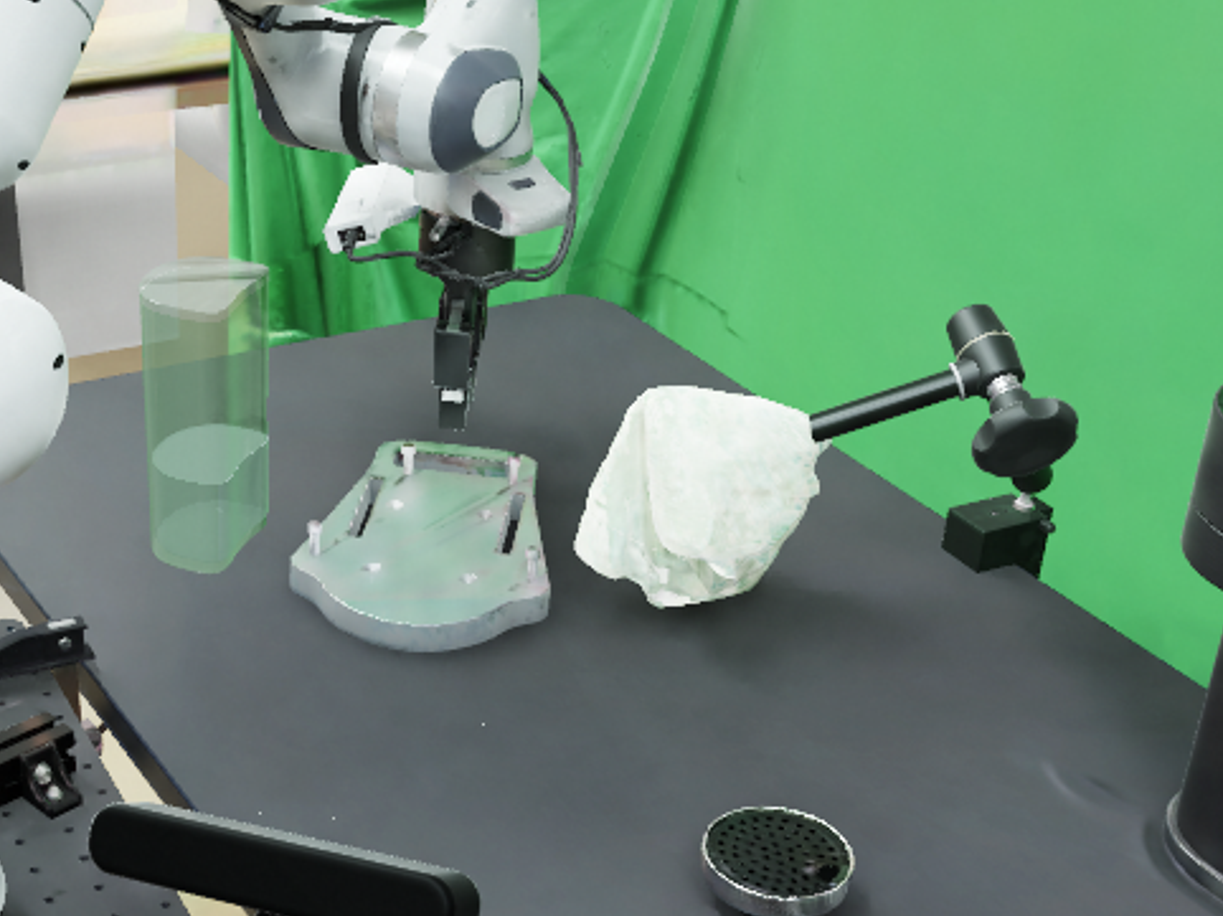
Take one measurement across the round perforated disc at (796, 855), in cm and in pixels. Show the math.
Real size ≈ 8.2 cm
Opposite edges: (711, 855), (849, 855)
Size in pixels = 849 - 711 = 138 px
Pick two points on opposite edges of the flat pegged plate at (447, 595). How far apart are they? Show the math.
Real size ≈ 18.0 cm
Opposite edges: (300, 546), (542, 546)
Size in pixels = 542 - 300 = 242 px
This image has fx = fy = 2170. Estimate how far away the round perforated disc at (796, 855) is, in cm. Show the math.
Distance = focal length × real size / size in pixels = 2170 × 8.2 / 138 = 128.9 cm
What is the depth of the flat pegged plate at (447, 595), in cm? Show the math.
Distance = focal length × real size / size in pixels = 2170 × 18.0 / 242 = 161.4 cm
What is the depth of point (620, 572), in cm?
151.7
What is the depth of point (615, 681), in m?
1.50
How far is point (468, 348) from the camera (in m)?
1.63
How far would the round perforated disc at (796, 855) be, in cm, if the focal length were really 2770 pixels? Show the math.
Distance = focal length × real size / size in pixels = 2770 × 8.2 / 138 = 164.6 cm
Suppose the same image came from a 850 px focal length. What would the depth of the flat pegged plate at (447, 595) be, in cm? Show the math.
Distance = focal length × real size / size in pixels = 850 × 18.0 / 242 = 63.2 cm
